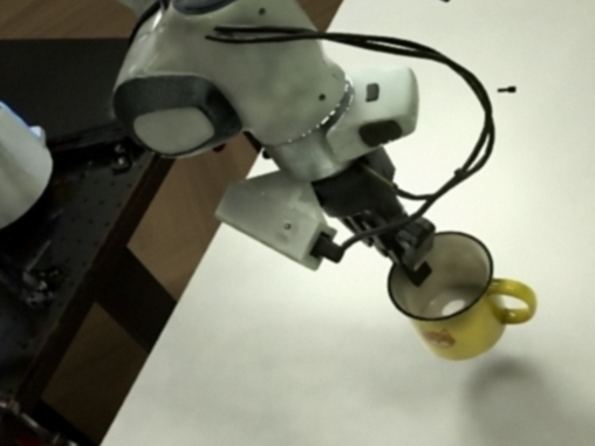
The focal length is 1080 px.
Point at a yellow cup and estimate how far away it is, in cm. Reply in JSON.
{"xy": [455, 297], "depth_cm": 103.6}
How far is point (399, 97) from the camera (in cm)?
84.2
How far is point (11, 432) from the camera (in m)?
1.246
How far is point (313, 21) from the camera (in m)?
2.676
